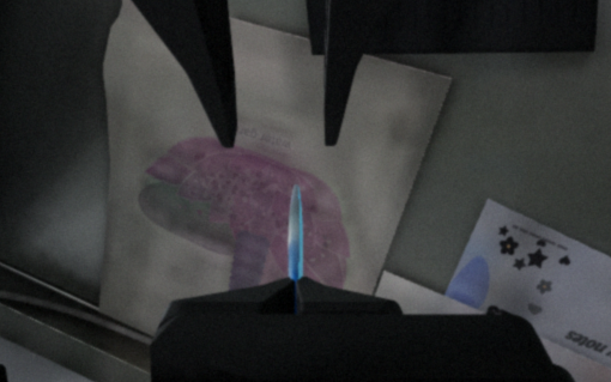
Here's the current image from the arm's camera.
Prompt: Tell which is farther away: the flat cyan slab near (x=297, y=250) or the white power strip cable near (x=137, y=337). Format: JSON
Response: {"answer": "white power strip cable"}

Prompt: Tell which is farther away: the spot at (x=180, y=334) or the spot at (x=460, y=73). Format: JSON
Response: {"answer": "spot at (x=460, y=73)"}

Prompt: Tell which is farther away: the spot at (x=274, y=152) or the spot at (x=393, y=26). Format: JSON
Response: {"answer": "spot at (x=274, y=152)"}

Prompt: Tell which is farther away: the spot at (x=522, y=223) or the spot at (x=194, y=174). Format: JSON
Response: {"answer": "spot at (x=194, y=174)"}

